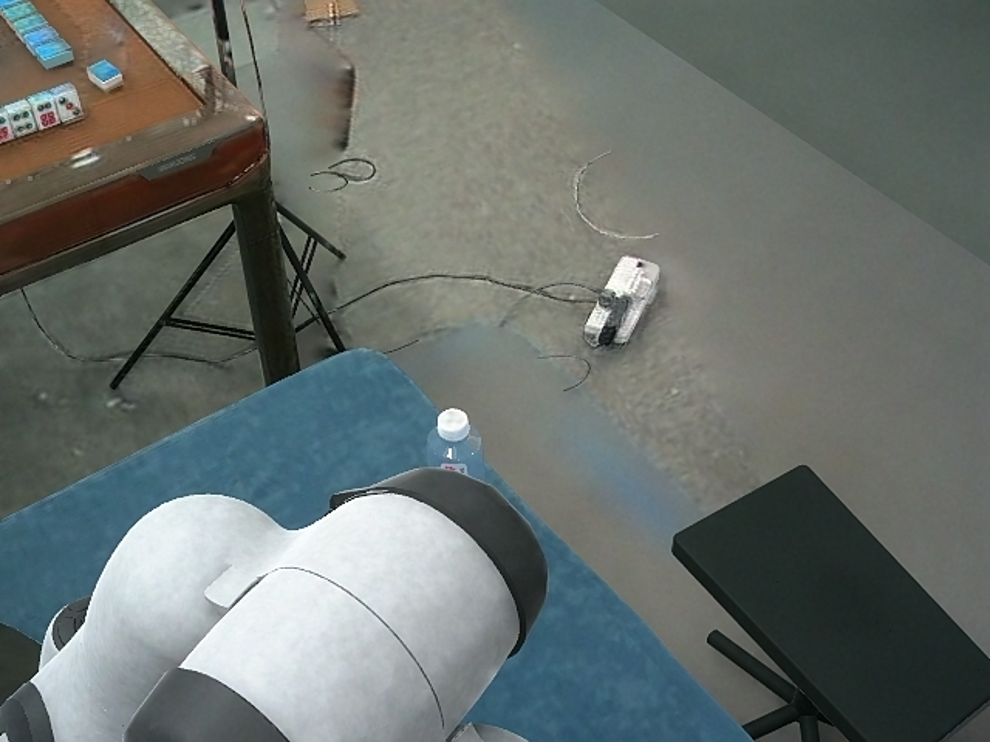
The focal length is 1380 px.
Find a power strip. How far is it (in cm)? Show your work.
Pixel: (605, 328)
Endpoints: (600, 294), (640, 314)
Span in the image = √((640 − 600)² + (314 − 294)²) = 45 px
Physical span ≈ 9.1 cm
Distance = focal length × physical span ÷ span in the image = 1380 × 9.1 ÷ 45 = 279.1 cm
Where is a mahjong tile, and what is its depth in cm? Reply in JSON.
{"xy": [47, 53], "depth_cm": 208.5}
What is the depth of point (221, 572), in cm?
64.7
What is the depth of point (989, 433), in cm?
262.5
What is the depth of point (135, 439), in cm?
260.5
